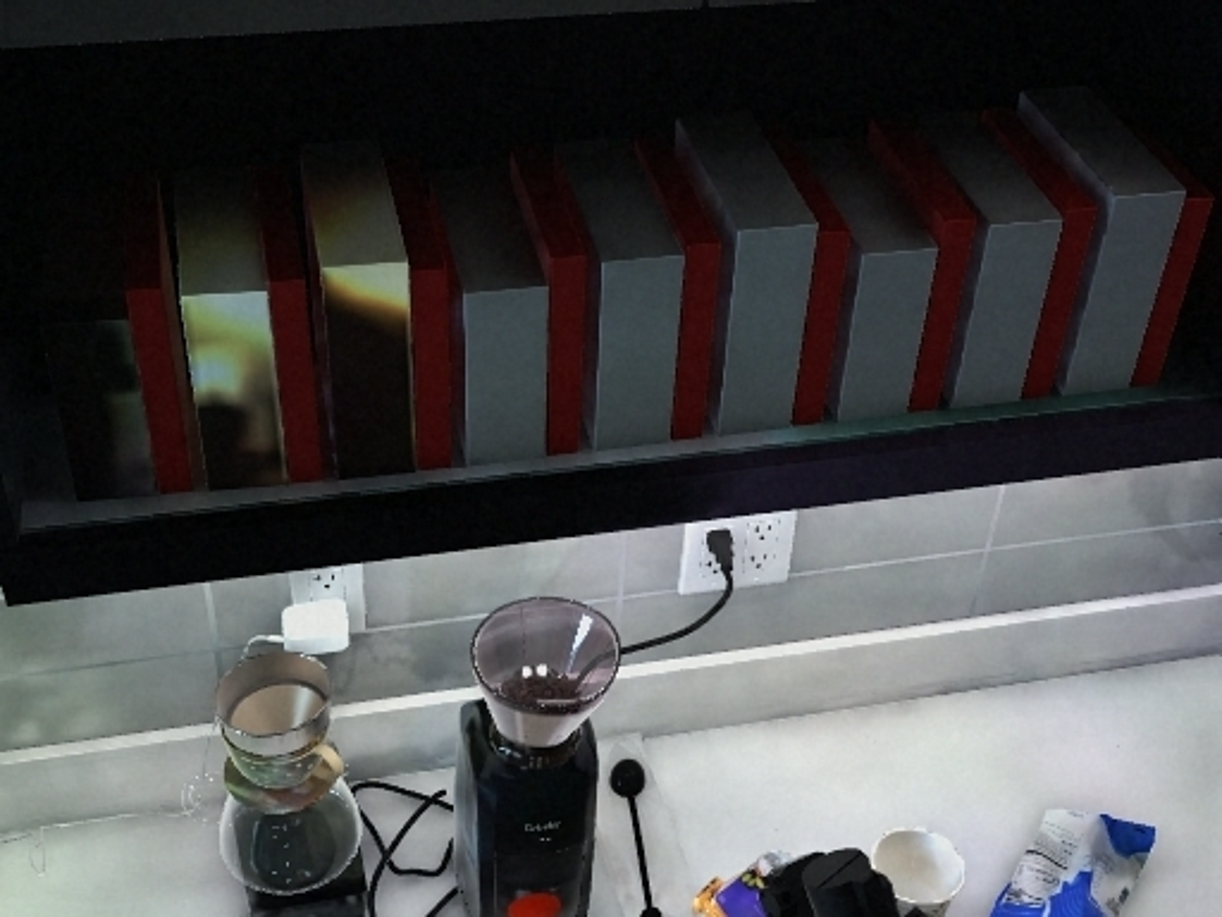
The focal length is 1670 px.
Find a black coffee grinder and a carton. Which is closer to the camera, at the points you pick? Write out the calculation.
Black coffee grinder: at (526, 815), depth ≈ 151.0 cm
Carton: at (361, 416), depth ≈ 111.1 cm
Comparison: 111.1 < 151.0
Closer: carton
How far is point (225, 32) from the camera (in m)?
0.89
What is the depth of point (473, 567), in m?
1.64
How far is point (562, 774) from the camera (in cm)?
151.4
